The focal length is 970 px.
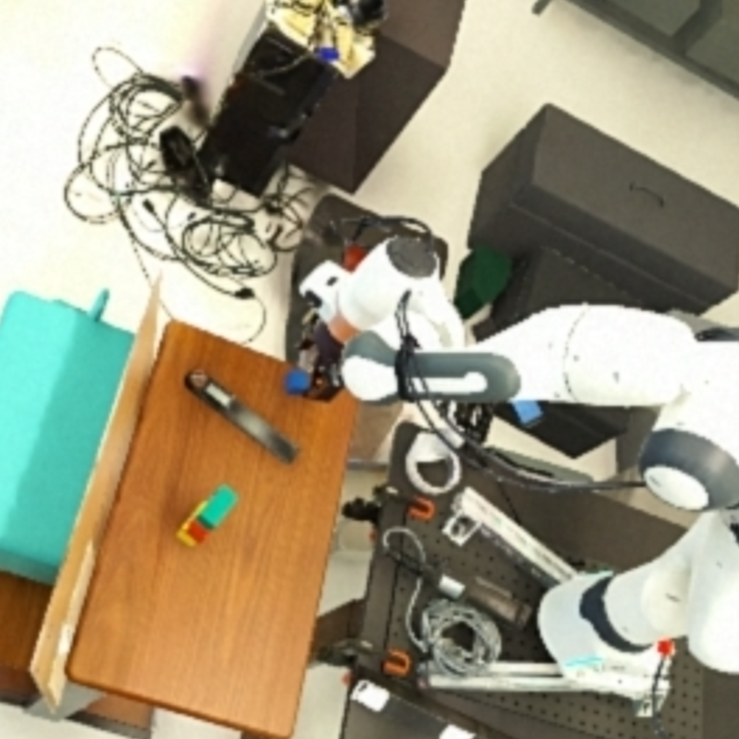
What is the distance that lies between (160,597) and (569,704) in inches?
28.12

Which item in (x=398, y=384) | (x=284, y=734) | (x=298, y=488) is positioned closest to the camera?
(x=398, y=384)

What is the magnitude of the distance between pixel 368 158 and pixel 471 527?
1.39 meters

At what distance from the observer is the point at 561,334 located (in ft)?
3.69

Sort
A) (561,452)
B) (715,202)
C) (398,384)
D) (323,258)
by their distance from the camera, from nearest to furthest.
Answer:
(398,384) < (323,258) < (561,452) < (715,202)

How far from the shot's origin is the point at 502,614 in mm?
1566

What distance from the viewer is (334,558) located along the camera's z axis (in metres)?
2.34

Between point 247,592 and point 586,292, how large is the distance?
164.2 centimetres

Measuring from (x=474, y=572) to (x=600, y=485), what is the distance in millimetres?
542

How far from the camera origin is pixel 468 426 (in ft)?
5.51

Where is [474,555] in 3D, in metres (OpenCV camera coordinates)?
(0.175, 0.314, 1.629)

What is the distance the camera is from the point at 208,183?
8.253 ft

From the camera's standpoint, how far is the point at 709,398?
1064 mm

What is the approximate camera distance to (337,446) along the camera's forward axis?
159.4 centimetres

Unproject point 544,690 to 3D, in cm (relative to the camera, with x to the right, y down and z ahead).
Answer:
(28.4, 52.2, 156.3)

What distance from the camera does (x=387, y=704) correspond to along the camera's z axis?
144.3cm

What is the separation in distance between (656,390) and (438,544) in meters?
0.63

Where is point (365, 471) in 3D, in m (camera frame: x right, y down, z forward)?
(-0.011, 0.255, 2.389)

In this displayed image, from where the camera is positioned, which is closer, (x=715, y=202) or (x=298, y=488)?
(x=298, y=488)

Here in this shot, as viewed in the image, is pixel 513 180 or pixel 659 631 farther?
pixel 513 180

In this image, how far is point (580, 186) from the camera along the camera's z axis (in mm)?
2781

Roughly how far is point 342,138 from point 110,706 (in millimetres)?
1583

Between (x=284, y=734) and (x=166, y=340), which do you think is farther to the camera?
(x=166, y=340)
